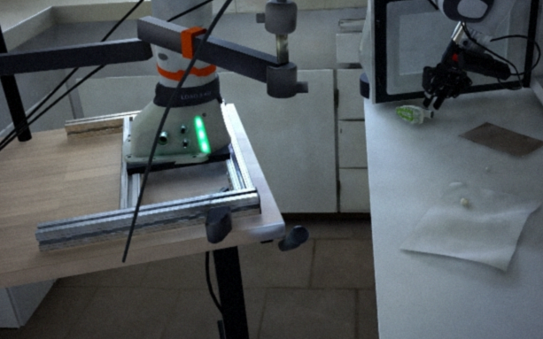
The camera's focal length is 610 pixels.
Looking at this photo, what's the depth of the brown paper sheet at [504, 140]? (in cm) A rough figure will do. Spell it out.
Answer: one hundred forty centimetres
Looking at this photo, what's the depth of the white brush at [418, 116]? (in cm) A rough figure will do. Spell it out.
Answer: one hundred fifty centimetres
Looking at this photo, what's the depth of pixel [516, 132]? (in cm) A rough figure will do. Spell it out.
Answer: one hundred forty-four centimetres
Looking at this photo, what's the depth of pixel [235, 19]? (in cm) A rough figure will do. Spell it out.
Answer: two hundred seventeen centimetres
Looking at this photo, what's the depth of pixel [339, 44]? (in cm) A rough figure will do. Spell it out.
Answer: two hundred fifteen centimetres
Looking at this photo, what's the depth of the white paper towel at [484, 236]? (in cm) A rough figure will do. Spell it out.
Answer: one hundred seven centimetres
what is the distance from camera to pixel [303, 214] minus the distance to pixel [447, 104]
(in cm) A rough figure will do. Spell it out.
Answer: ninety-five centimetres
